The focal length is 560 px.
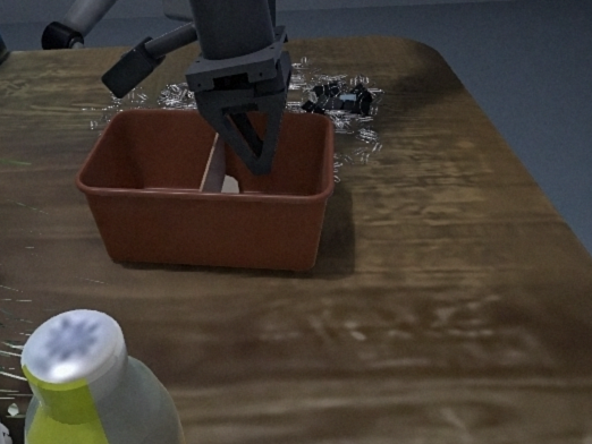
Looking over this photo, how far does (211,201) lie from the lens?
434 millimetres

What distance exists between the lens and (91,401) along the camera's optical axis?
0.200 m

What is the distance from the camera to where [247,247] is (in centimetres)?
46.9

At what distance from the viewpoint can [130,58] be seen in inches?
16.34

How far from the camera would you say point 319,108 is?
69.7cm

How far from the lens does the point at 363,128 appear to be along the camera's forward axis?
67.8 centimetres

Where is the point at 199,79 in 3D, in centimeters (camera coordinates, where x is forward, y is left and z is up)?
(39.0, 7.0, 10.1)

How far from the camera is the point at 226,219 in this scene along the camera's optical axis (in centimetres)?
44.7

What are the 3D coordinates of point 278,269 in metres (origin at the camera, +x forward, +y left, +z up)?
(0.487, 0.018, -0.040)

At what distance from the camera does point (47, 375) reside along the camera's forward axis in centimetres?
19.4

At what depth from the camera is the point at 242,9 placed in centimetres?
38.9

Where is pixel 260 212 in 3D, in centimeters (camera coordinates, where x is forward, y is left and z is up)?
(44.1, 3.0, 0.8)
